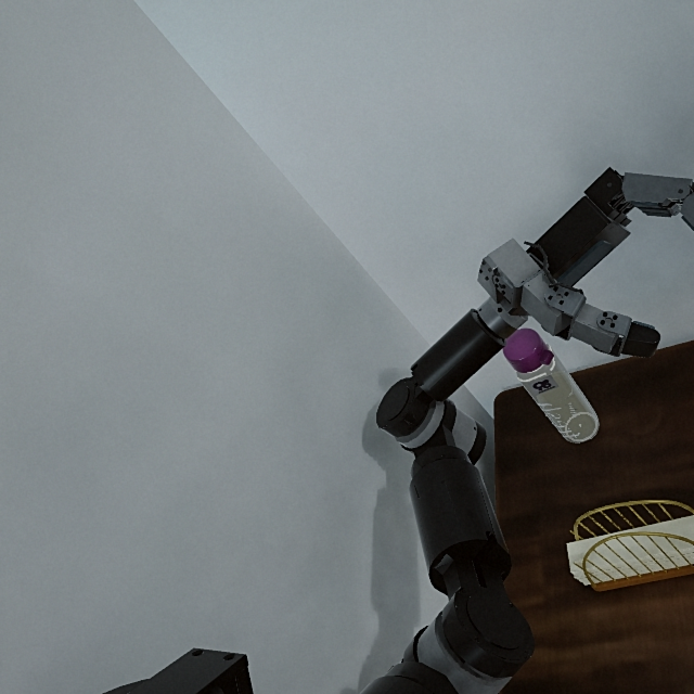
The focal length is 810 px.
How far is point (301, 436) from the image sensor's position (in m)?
0.807

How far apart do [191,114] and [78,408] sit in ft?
1.174

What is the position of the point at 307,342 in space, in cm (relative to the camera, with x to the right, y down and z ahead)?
(-4.2, -0.5, 86.7)

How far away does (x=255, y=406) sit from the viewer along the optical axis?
0.756 metres

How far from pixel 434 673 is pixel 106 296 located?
1.255 ft

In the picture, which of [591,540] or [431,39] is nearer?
[431,39]

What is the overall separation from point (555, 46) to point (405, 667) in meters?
0.573

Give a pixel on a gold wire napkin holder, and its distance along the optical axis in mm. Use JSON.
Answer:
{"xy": [631, 579], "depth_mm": 918}

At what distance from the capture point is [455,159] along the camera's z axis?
0.887 m

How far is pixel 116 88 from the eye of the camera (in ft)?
2.348

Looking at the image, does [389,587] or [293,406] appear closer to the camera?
[293,406]

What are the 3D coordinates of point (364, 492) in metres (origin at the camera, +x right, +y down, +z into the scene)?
(0.019, 0.158, 0.879)

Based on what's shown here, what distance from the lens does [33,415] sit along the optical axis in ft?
1.779

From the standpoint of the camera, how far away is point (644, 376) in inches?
42.25

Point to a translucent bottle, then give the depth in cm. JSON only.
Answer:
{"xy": [555, 402], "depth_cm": 100.2}

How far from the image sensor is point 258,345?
0.788 m

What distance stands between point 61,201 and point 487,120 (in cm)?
44.6

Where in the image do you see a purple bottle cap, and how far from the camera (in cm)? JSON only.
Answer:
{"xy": [529, 346], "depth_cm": 94.3}

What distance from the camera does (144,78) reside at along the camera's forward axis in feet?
2.477

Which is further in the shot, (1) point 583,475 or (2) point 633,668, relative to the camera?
(1) point 583,475
